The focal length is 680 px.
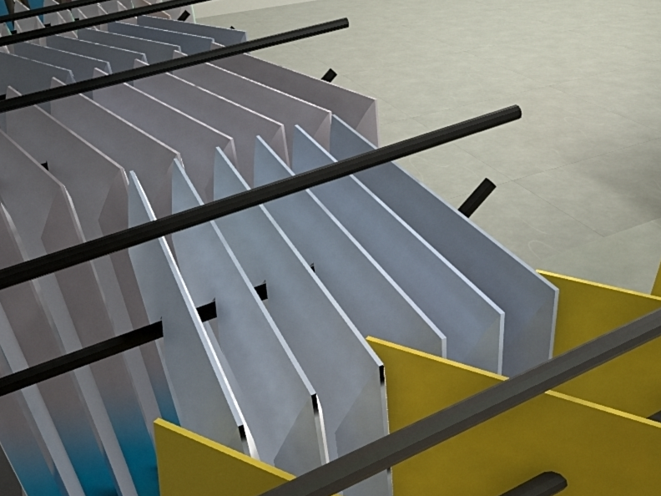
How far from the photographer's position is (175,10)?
64.0 centimetres

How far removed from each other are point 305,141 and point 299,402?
0.456ft

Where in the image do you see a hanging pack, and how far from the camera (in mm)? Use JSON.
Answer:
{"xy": [38, 461], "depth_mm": 316}

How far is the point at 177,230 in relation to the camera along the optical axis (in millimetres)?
197

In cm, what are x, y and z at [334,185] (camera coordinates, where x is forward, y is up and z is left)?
(24.4, 2.2, -0.2)

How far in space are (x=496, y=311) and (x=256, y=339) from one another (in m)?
0.062

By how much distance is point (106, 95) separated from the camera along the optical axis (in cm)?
37.3

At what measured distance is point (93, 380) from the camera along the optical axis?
0.320 m

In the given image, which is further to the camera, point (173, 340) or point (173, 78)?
point (173, 78)

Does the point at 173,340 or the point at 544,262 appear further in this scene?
the point at 544,262

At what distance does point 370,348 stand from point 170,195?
156 mm

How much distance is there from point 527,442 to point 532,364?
0.037 metres

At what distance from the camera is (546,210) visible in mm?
2299

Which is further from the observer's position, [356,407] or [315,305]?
[315,305]

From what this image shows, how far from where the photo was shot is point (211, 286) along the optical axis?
0.714 feet

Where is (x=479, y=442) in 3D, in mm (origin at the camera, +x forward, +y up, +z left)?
(154, -45, -35)

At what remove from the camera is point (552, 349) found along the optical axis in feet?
0.574

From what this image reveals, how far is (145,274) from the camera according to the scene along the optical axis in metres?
0.233
